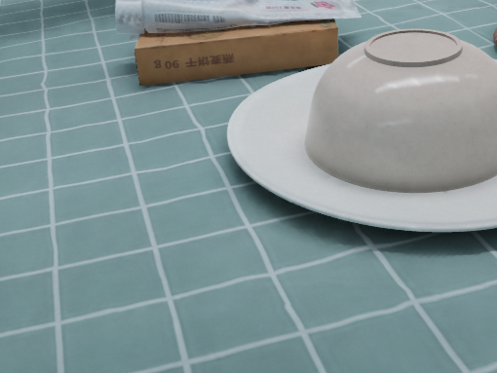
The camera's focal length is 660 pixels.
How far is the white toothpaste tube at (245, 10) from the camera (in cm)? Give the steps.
Actual span: about 16.3 cm
Edges: (142, 10), (358, 10)
Span in the image = 358 - 142 = 216 px
Depth = focal length * actual span / span in the image = 660 * 16.3 / 216 = 49.8 cm
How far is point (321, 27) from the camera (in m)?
0.477
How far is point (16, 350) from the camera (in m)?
0.266
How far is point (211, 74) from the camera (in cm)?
48.9
